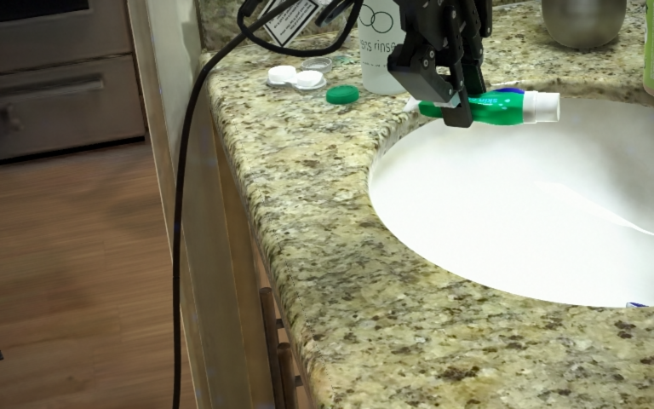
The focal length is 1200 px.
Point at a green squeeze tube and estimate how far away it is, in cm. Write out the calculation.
Pixel: (487, 110)
Edges: (502, 88), (502, 125)
Size in pixels = 125 − 88 = 37 px
Actual size ≈ 2.9 cm
Distance = focal length × actual size ÷ size in pixels = 1200 × 2.9 ÷ 37 = 94.1 cm
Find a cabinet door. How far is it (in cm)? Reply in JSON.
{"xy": [291, 391], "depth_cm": 98.9}
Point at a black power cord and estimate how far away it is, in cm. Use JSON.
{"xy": [218, 58], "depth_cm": 127.2}
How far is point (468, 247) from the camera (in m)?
1.135
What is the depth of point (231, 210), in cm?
145.7
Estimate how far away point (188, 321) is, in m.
1.516
